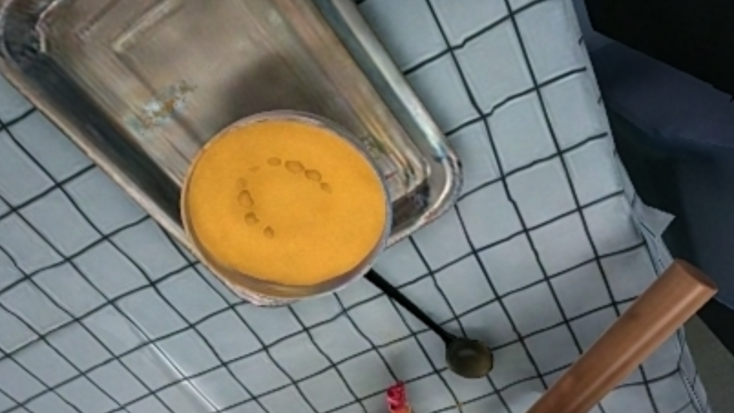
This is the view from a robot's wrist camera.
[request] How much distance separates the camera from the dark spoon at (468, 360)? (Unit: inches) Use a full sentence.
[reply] The distance from the camera to the dark spoon at (468, 360) is 16.2 inches.
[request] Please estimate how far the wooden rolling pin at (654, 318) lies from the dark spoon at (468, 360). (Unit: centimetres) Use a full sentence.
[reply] The distance from the wooden rolling pin at (654, 318) to the dark spoon at (468, 360) is 14.6 centimetres.
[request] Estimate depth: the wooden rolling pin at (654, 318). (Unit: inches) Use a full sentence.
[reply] The estimated depth of the wooden rolling pin at (654, 318) from the camera is 12.3 inches.
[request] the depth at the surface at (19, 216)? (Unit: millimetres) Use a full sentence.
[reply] Along the camera's viewing axis, the surface at (19, 216) is 338 millimetres out.
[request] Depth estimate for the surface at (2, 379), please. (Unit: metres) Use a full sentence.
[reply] Seen from the camera, the surface at (2, 379) lies at a depth of 0.414 metres.
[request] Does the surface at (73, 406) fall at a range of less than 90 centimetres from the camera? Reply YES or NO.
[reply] YES.
